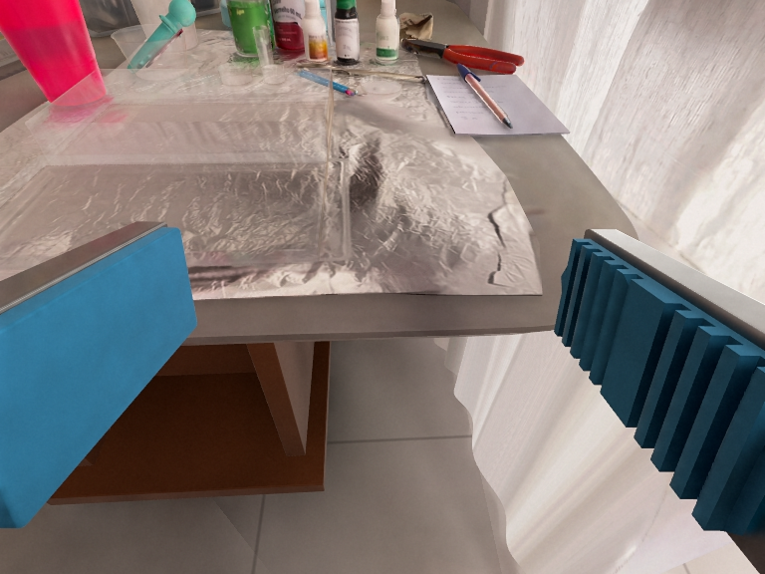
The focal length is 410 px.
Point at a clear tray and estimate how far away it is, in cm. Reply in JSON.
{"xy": [292, 116], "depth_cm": 34.8}
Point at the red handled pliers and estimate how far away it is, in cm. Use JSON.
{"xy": [411, 46], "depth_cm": 47.2}
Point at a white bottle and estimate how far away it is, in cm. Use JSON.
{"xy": [387, 36], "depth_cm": 44.0}
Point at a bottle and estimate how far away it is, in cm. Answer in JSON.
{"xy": [352, 49], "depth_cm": 44.3}
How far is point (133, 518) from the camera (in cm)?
82.0
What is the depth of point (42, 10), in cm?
30.9
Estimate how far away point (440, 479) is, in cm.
87.9
